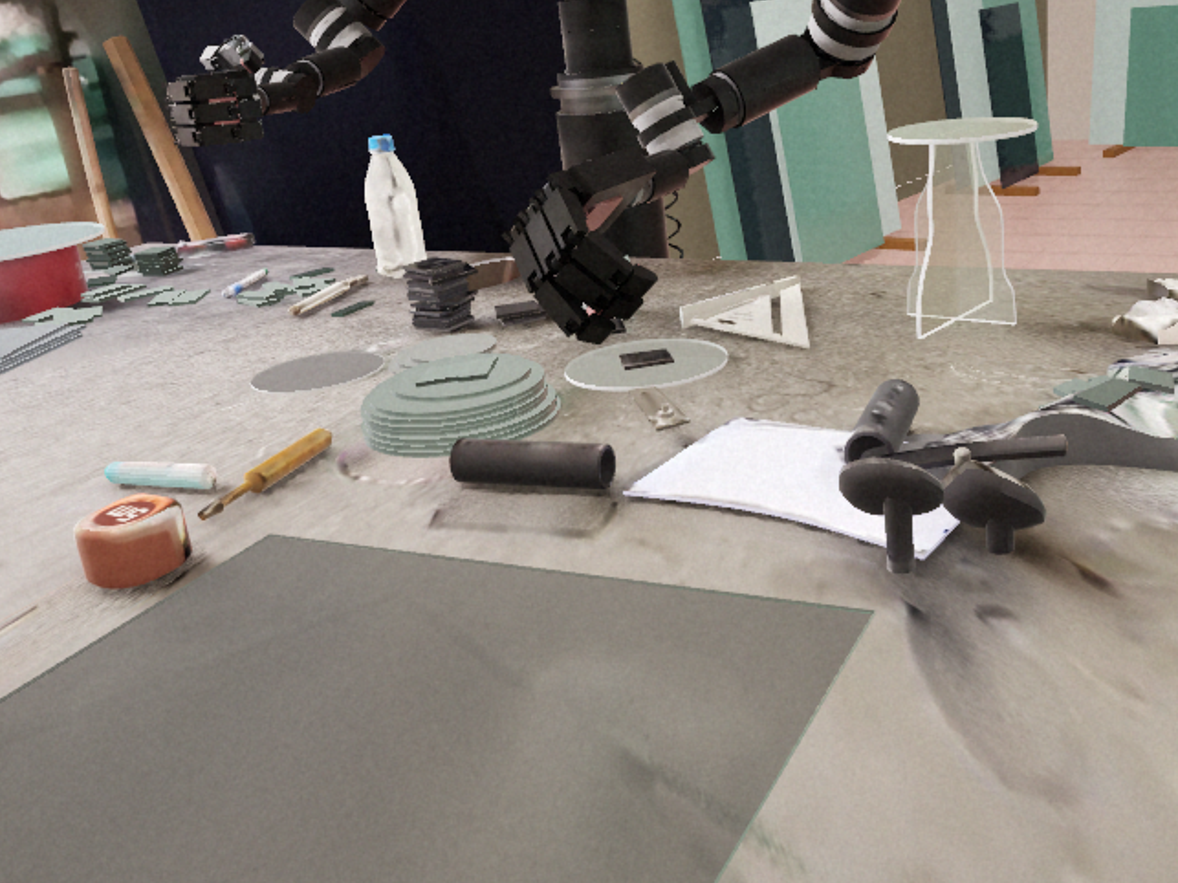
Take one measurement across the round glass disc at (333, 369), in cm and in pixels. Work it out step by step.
True size ≈ 14.6 cm
Opposite edges: (251, 383), (384, 361)
Apparent size = sqrt((384 - 251)^2 + (383 - 361)^2) = 135 px
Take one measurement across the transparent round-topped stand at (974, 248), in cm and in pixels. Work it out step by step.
True size ≈ 21.3 cm
Opposite edges: (961, 119), (982, 321)
Apparent size = sqrt((982 - 961)^2 + (321 - 119)^2) = 203 px
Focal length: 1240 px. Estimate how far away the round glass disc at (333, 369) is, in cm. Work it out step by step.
Distance = focal length * true size / apparent size = 1240 * 14.6 / 135 = 134.1 cm
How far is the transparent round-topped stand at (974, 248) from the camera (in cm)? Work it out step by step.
Distance = focal length * true size / apparent size = 1240 * 21.3 / 203 = 130.1 cm
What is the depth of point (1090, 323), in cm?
128.1
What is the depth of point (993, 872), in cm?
53.8
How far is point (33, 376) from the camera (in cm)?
149.9
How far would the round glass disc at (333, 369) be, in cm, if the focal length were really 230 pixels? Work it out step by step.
Distance = focal length * true size / apparent size = 230 * 14.6 / 135 = 24.9 cm
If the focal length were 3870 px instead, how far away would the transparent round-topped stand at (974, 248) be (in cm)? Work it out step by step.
Distance = focal length * true size / apparent size = 3870 * 21.3 / 203 = 406.1 cm
